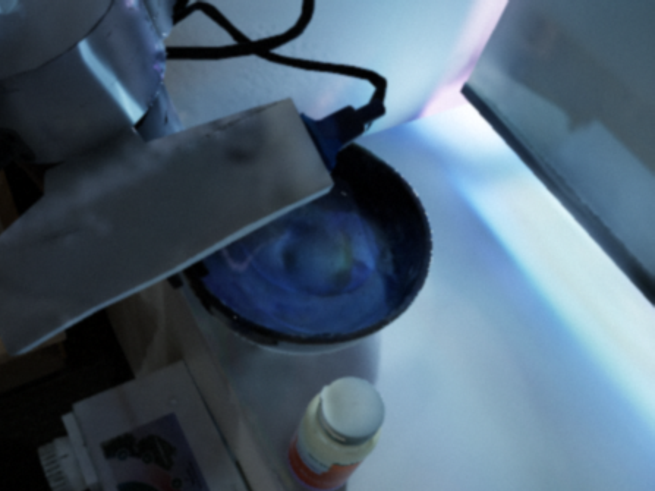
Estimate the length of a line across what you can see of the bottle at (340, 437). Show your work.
Physical span: about 4.6 cm
Endpoints: (304, 413), (367, 455)
Span in the image = sqrt((367 - 304)^2 + (455 - 413)^2) = 76 px
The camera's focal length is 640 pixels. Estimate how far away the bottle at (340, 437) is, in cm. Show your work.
Depth = focal length * physical span / span in the image = 640 * 4.6 / 76 = 38.7 cm
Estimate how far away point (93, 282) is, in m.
0.227
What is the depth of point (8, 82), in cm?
20.8
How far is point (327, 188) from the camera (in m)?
0.238
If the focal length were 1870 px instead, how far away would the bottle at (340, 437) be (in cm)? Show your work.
Depth = focal length * physical span / span in the image = 1870 * 4.6 / 76 = 113.2 cm
